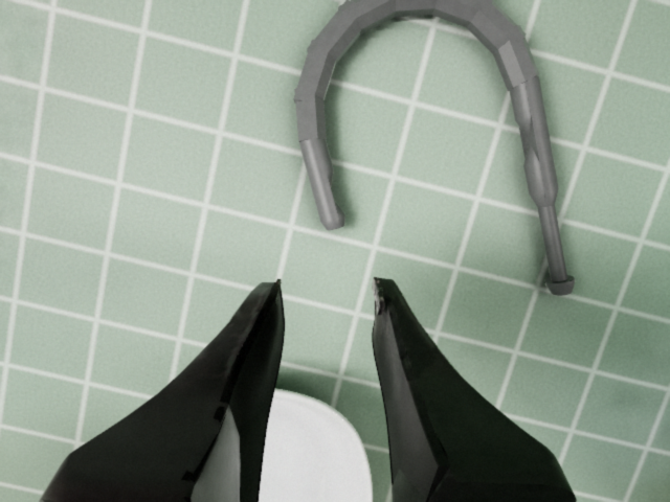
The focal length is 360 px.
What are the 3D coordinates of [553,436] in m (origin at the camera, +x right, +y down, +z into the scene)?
(0.132, 0.112, 0.216)

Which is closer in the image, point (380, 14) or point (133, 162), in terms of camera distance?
point (380, 14)

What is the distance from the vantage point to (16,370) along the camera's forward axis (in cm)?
20.8

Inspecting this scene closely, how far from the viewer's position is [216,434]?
6.2 cm

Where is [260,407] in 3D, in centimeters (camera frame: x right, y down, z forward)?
(-2.0, 4.2, 9.6)

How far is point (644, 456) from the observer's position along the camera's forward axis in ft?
0.717

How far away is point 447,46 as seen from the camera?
0.185 metres

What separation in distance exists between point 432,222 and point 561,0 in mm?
128

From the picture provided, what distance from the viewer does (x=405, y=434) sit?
0.078 m

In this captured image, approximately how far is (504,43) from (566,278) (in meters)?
0.124

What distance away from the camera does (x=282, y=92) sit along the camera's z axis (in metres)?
0.187

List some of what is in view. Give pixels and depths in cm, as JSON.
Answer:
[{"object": "shackle", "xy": [479, 14], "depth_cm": 17.0}]

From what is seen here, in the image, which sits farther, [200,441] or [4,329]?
[4,329]

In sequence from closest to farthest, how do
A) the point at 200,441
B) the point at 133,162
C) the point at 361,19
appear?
the point at 200,441
the point at 361,19
the point at 133,162

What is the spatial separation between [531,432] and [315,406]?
0.452 ft

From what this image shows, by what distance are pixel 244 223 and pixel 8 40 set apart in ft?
0.490

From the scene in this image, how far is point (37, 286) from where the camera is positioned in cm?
20.1

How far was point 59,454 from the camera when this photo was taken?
0.216 m
